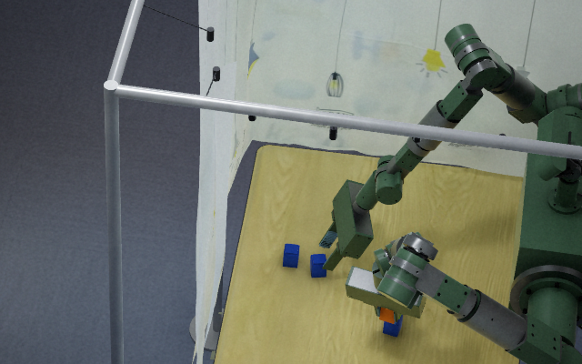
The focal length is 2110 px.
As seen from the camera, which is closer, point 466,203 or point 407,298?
point 407,298

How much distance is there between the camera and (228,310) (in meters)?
4.439

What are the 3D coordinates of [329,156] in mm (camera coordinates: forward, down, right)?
(4770, -59, 87)

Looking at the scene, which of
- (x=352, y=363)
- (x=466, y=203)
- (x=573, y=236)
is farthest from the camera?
(x=466, y=203)

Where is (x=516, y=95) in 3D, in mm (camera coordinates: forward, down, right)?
(4250, -175, 455)

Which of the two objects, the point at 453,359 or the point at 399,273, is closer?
the point at 399,273

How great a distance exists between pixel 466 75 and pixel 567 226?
13.81 inches

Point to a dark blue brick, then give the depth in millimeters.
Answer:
(316,264), 4487 millimeters

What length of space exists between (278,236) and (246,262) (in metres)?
0.105

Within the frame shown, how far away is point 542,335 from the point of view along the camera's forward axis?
381.1 cm

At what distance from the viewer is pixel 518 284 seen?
4.023m

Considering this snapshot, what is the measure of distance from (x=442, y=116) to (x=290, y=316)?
0.589 m

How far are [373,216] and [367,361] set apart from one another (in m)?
0.413

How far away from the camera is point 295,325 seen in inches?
173.99

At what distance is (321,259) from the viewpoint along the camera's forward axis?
449.2cm

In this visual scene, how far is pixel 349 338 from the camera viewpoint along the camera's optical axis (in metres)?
4.400

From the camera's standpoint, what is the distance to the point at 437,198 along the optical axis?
469.2cm

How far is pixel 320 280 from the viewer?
14.792 feet
